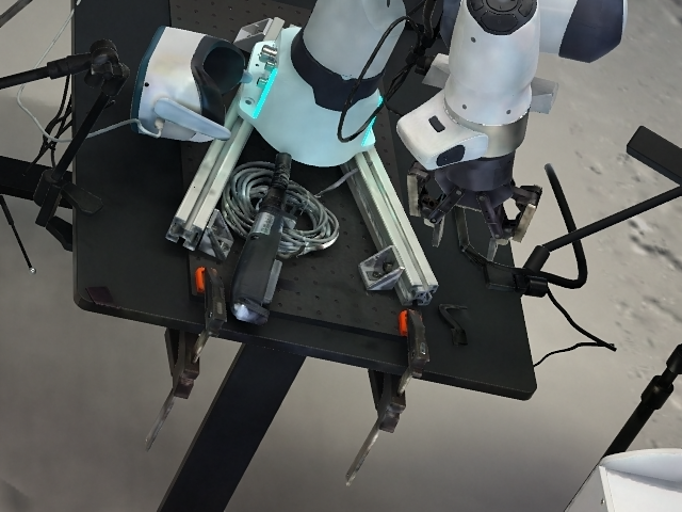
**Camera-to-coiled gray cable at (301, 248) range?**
301 cm.

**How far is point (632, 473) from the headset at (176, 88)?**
71 cm.

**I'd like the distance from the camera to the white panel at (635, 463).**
287 cm.

